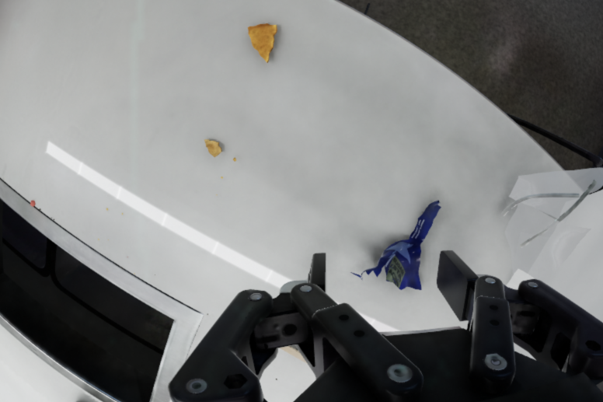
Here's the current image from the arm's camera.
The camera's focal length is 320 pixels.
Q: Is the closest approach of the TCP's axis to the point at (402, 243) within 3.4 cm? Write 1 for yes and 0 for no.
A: 1
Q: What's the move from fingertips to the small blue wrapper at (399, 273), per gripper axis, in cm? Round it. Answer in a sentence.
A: In the end effector's own frame, reaching the small blue wrapper at (399, 273) takes a move of 1 cm right, 1 cm down and 1 cm forward.
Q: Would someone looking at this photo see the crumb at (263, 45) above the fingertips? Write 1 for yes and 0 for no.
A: 1.
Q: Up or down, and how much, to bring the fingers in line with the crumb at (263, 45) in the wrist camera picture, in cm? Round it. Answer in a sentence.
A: In the tool frame, the up-or-down offset from the tool line to the crumb at (263, 45) is 12 cm up.
